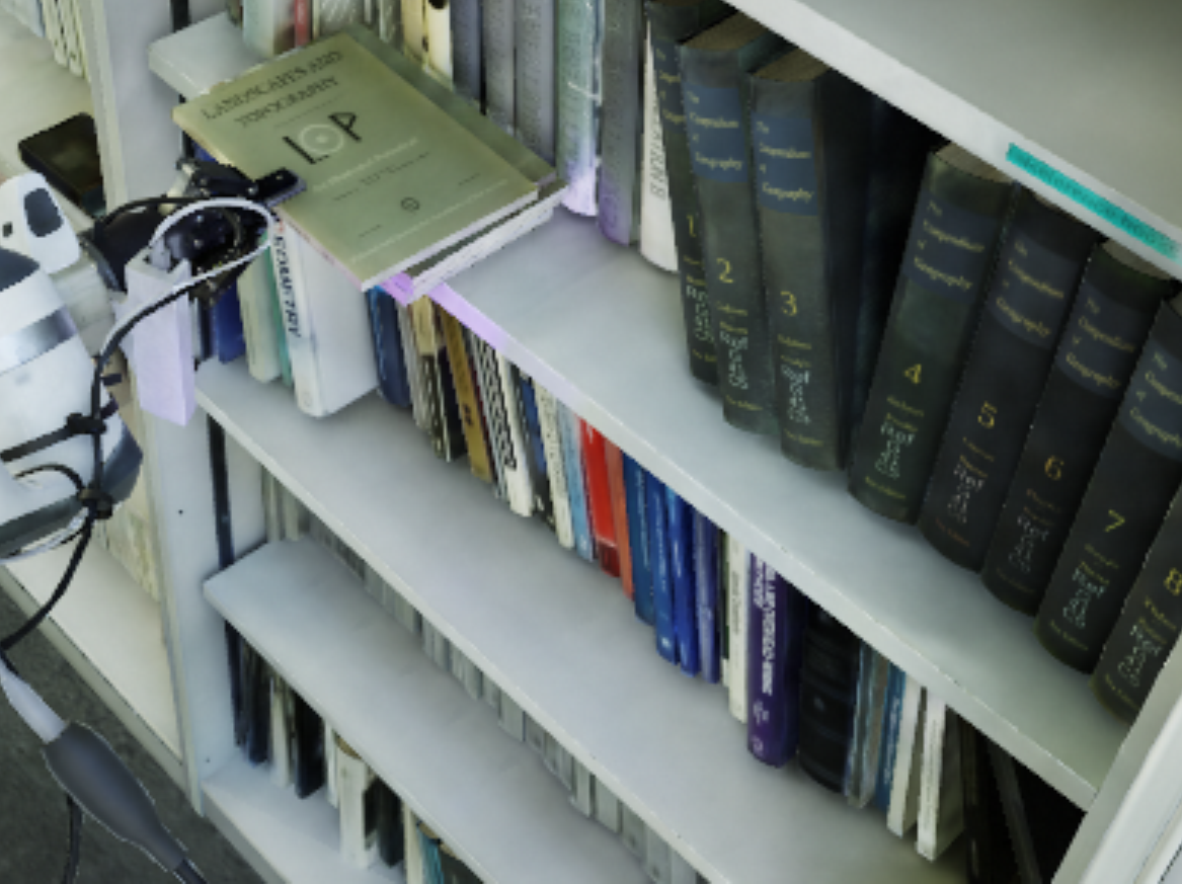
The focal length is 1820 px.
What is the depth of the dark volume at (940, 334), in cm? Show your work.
Physical size ~ 5.3 cm
Edges: (887, 319), (971, 344)
Size in pixels = sqrt((971 - 887)**2 + (344 - 319)**2) = 88 px
Distance = focal length * physical size / size in pixels = 1820 * 5.3 / 88 = 109.6 cm
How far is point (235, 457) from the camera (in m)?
1.96
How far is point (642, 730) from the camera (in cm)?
153.5
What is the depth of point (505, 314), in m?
1.32
